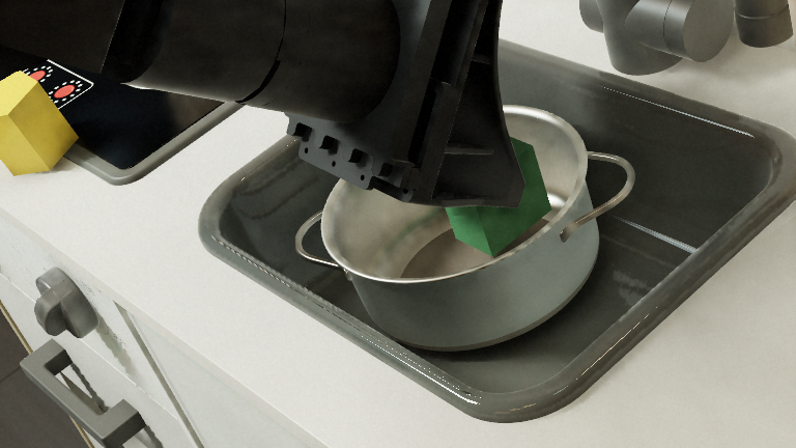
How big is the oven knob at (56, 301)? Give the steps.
Physical span ~ 3.9 cm
Endpoints: (38, 277), (83, 337)
Span in pixels = sqrt((83 - 38)**2 + (337 - 277)**2) = 75 px
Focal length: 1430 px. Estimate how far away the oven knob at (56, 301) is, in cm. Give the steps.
Distance from the camera = focal length * physical span / span in pixels = 1430 * 3.9 / 75 = 74.4 cm
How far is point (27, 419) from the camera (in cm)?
151.4
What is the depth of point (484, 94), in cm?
59.7
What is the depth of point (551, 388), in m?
0.494
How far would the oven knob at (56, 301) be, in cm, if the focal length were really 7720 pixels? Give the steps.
Distance from the camera = focal length * physical span / span in pixels = 7720 * 3.9 / 75 = 401.4 cm
